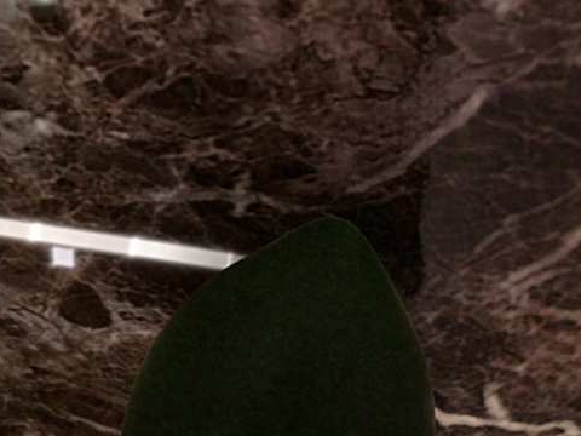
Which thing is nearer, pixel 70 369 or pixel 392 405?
pixel 392 405

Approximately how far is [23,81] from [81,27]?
21 mm

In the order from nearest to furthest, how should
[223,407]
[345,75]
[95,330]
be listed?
1. [223,407]
2. [345,75]
3. [95,330]

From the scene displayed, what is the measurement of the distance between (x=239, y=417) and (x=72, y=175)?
3.06 inches

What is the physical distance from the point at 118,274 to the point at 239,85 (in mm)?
67

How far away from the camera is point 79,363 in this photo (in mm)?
129

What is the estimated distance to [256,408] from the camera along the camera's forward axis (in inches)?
2.43

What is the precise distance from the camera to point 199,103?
93mm

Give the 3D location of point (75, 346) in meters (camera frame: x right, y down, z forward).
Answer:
(-0.071, 0.043, 0.126)

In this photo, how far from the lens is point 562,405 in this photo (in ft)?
0.428

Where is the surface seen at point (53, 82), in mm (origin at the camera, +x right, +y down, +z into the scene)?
(-57, -33, 92)

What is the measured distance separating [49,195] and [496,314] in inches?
5.37

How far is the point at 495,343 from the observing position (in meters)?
0.120

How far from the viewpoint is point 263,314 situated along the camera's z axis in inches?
2.68

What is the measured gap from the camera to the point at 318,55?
0.088m

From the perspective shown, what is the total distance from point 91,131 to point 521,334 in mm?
140

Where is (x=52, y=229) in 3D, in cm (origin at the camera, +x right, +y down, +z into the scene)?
(-6.8, 0.3, 10.8)

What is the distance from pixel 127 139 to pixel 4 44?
1.32 inches

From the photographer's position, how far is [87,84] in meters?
0.092

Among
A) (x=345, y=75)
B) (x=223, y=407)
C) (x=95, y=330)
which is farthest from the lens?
(x=95, y=330)

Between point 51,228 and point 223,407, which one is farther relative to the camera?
point 51,228

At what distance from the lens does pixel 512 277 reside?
0.110 metres

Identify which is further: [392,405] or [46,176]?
[46,176]
